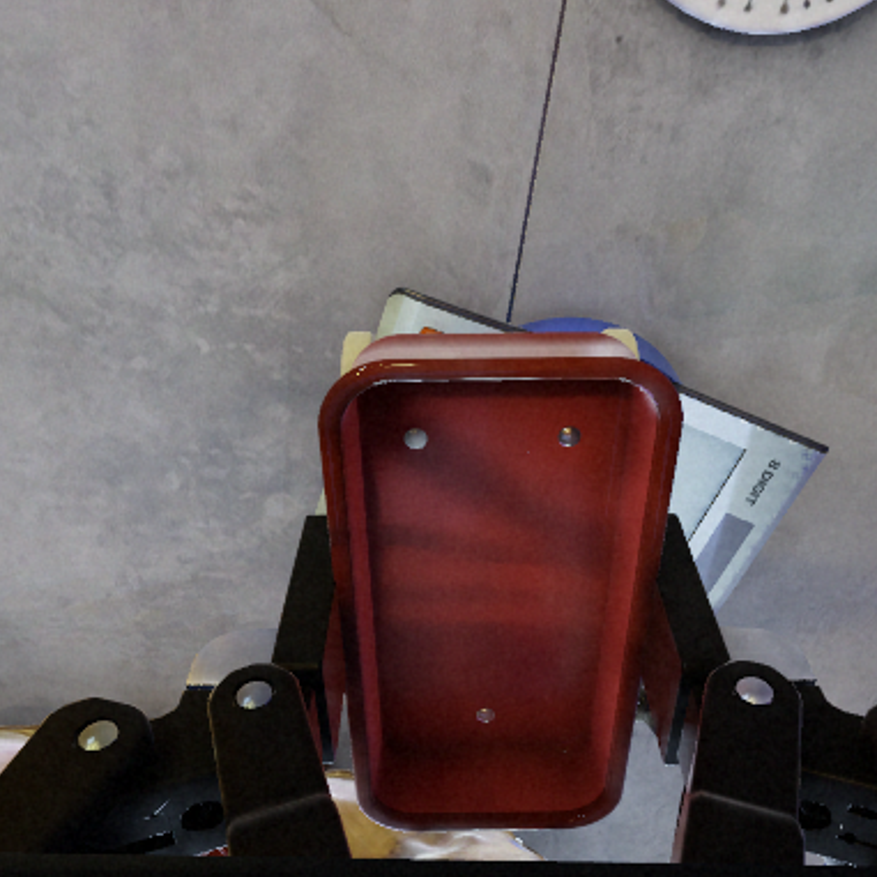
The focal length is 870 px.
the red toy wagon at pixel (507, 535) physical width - 4.9 cm
